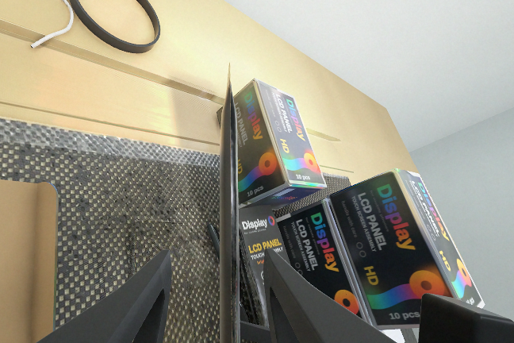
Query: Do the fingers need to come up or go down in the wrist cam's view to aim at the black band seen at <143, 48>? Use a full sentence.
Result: Seen from the hand camera, aiming at the black band calls for a shift up.
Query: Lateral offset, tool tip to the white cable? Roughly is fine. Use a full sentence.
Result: The horizontal offset in the image from the tool tip to the white cable is 21 cm to the left.
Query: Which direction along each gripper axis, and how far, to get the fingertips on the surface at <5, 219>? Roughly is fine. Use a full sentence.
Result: The TCP reaches the surface at <5, 219> after a tool-frame translation of 14 cm to the left, 2 cm down and 6 cm forward.
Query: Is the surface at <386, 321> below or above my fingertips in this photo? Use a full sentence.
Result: The surface at <386, 321> appears below the fingertips in the photo.
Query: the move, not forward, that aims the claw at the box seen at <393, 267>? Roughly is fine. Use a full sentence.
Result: To face the box seen at <393, 267> head-on, the hand should translate 21 cm to the right and 16 cm down.
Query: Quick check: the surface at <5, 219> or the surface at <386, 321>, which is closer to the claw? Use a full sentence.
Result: Between the surface at <5, 219> and the surface at <386, 321>, my fingertips are closest to the surface at <5, 219>.
